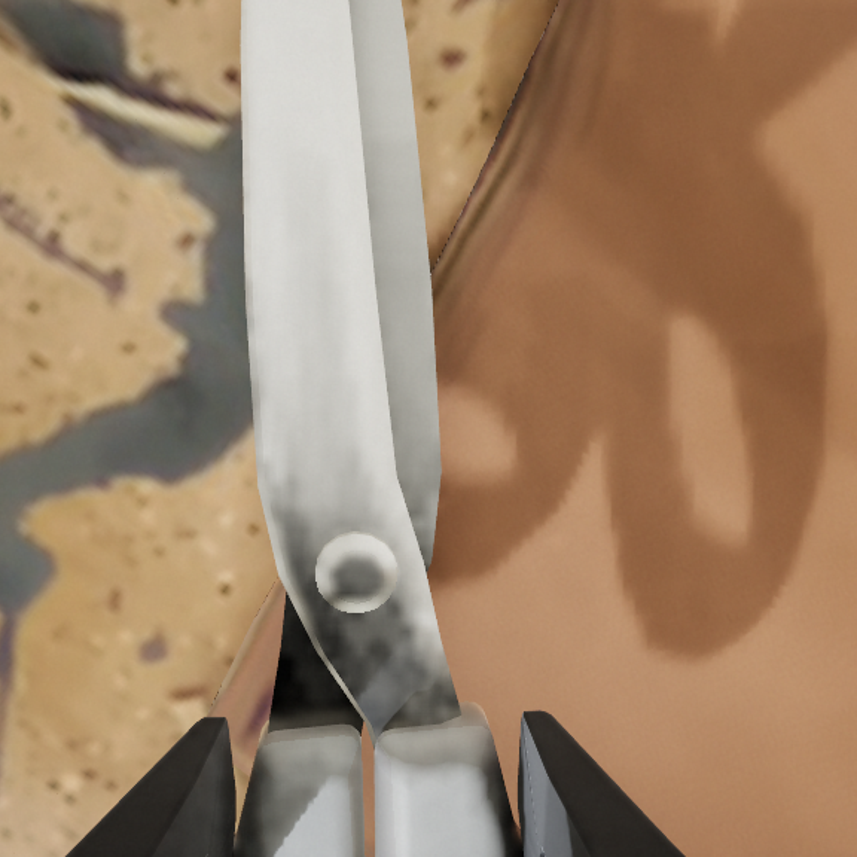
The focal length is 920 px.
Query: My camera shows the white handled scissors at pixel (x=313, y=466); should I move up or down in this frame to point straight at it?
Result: Move the hand up.
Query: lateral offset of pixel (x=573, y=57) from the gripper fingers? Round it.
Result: For pixel (x=573, y=57): 3cm right.
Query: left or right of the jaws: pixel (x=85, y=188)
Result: Left.
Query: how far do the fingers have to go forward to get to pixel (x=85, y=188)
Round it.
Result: Around 7cm forward.
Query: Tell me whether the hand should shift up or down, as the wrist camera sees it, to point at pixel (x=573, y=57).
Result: Direction: up.
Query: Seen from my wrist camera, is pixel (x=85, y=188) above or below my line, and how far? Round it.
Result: Just 5cm up.
